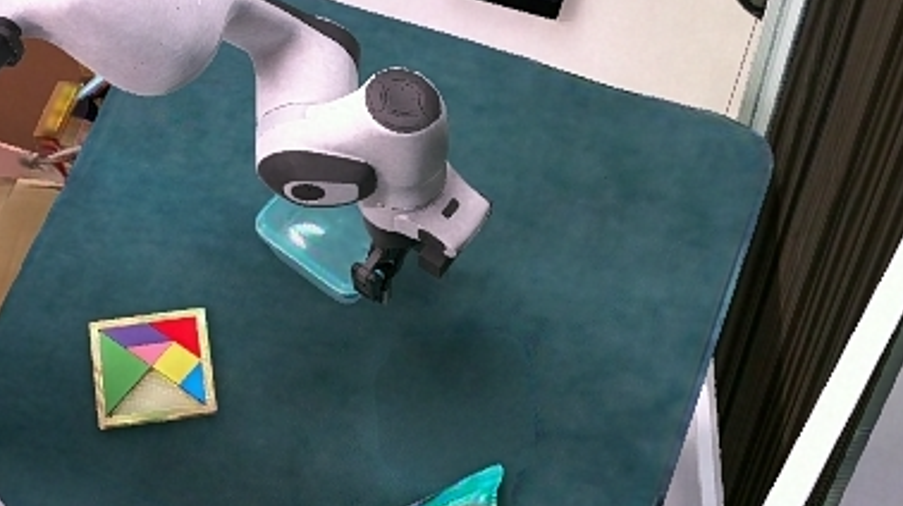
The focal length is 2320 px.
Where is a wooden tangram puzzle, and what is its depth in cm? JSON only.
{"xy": [168, 402], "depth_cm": 236.3}
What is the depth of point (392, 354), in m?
2.400
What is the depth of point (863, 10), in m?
2.070
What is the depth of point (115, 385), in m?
2.364
